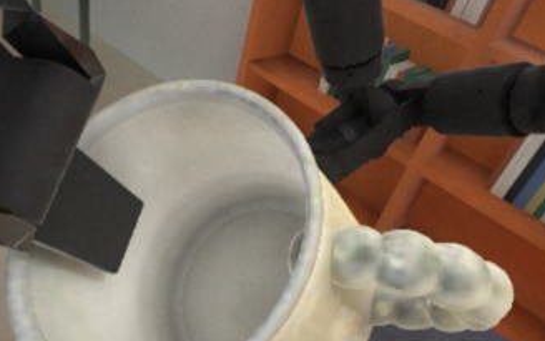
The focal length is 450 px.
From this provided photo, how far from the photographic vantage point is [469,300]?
0.10 meters

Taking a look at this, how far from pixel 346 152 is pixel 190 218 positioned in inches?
12.67

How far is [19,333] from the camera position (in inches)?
3.94

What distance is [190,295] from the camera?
17.8 cm

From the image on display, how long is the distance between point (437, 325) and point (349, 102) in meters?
0.40

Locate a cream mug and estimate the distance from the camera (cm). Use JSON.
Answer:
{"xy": [223, 300], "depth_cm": 17.3}

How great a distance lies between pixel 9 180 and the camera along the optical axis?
0.07 m

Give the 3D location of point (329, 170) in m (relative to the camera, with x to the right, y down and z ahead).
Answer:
(0.064, 0.002, 0.506)

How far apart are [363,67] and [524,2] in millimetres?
1193

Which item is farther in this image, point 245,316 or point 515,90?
point 515,90

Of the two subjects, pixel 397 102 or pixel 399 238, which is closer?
pixel 399 238

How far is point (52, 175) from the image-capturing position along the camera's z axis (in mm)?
71

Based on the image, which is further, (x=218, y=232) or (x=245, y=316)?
(x=218, y=232)

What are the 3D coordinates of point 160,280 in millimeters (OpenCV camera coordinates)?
(-44, 44, 176)

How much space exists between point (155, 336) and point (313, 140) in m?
0.37

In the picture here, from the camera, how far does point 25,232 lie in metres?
0.07

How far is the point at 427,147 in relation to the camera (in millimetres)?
1511

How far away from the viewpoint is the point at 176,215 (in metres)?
0.17
